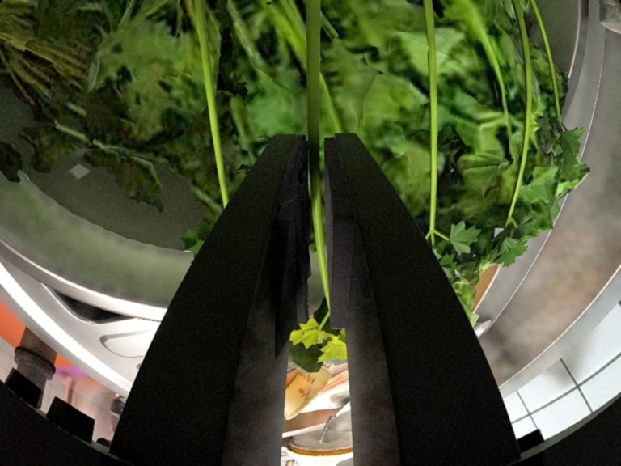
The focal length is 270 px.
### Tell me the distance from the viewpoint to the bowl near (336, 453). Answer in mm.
I'd estimate 578 millimeters.

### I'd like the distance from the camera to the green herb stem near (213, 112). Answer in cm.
About 9.0 centimeters from the camera.

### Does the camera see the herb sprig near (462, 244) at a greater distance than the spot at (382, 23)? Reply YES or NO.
YES

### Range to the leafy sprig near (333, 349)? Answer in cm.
Roughly 11.0 centimeters from the viewpoint.

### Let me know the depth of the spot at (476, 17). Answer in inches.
I'd estimate 2.5 inches.

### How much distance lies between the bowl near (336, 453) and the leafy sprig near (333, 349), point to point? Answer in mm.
I get 749 millimeters.

